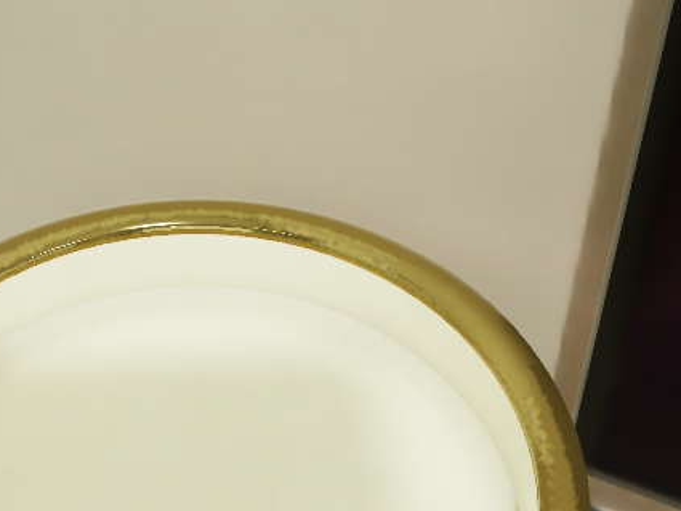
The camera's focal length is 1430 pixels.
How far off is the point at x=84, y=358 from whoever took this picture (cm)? 11.1 cm
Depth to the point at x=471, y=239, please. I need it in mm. 156 mm
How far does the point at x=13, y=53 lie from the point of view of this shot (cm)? 16.7 cm
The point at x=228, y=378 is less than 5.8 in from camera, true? yes
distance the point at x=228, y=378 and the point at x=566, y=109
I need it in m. 0.048 m
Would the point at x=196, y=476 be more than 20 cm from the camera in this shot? no
